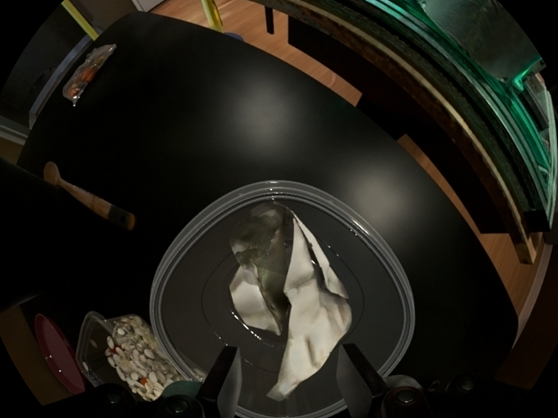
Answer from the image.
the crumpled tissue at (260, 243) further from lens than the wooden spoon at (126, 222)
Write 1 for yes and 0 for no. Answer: 0
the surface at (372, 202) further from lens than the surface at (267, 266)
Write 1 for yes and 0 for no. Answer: 1
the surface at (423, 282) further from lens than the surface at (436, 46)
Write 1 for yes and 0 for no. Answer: 1
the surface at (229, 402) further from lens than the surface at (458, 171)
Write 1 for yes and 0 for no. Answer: 0
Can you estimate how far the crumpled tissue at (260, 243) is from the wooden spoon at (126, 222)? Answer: 0.167 m
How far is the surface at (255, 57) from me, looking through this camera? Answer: 0.224 m
